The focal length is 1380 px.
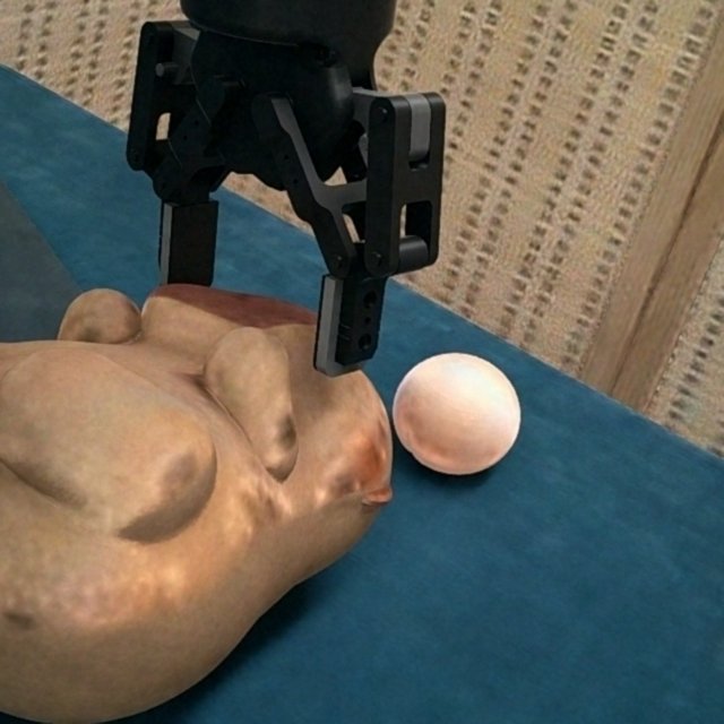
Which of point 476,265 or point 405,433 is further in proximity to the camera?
point 476,265

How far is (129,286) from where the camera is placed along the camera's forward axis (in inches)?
29.75

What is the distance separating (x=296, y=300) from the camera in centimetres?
78.8

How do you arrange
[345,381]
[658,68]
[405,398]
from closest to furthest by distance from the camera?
[345,381] → [405,398] → [658,68]

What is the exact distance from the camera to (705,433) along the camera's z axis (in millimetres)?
1066

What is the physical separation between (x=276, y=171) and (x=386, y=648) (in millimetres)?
202

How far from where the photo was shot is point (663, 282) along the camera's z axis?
3.418 feet

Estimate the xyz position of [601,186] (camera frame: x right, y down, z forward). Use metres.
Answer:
(0.183, -0.135, 1.059)

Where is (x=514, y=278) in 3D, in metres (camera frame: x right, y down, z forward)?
(0.125, -0.068, 1.134)

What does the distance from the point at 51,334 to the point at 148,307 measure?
0.621 ft

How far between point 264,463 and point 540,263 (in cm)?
68.2

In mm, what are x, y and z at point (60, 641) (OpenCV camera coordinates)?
(-90, 83, 413)

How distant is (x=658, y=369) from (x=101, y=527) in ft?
2.38

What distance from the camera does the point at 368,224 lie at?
45.9 cm

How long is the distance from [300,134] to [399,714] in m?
0.23

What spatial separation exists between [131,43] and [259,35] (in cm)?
78.2

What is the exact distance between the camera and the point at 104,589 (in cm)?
41.2

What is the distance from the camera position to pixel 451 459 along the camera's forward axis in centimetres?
65.3

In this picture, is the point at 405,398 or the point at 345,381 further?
the point at 405,398

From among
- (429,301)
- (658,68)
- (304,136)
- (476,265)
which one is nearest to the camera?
(304,136)

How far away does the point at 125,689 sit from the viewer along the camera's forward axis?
1.431 feet

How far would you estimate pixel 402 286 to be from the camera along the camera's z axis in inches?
32.84

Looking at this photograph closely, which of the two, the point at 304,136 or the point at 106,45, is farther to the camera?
the point at 106,45
